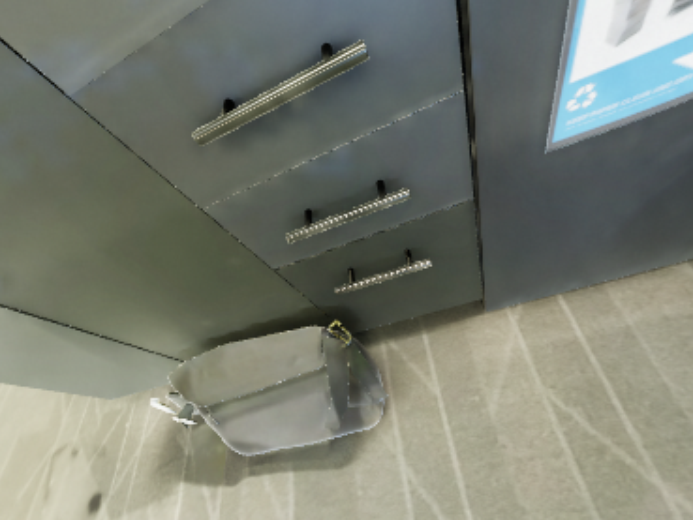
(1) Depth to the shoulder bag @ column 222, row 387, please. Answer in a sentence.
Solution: The camera is separated from the shoulder bag @ column 222, row 387 by 60.4 cm.
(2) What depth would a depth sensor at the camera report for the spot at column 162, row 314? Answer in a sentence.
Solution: Relative to the camera, the spot at column 162, row 314 sits at a depth of 55.3 cm.
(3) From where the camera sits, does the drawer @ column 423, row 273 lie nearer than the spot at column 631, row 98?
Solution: no
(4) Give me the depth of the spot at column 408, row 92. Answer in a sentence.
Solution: From the viewpoint of this photo, the spot at column 408, row 92 is 29.1 cm away.
